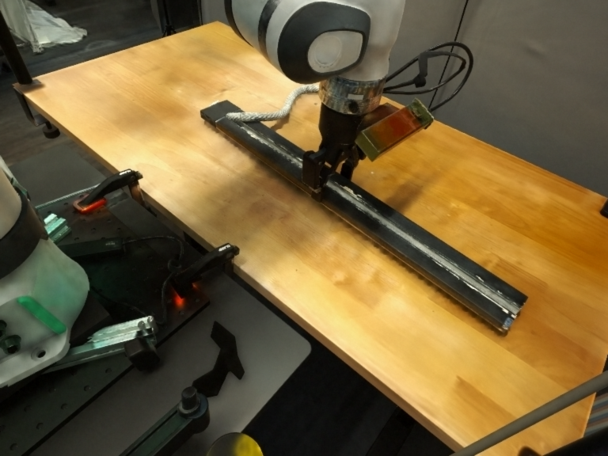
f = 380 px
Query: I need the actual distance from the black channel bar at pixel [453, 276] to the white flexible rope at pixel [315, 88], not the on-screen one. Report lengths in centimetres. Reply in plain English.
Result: About 58 cm apart.
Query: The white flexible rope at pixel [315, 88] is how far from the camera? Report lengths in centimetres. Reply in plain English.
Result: Around 92 cm.
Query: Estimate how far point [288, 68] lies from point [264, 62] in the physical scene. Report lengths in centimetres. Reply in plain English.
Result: I get 67 cm.
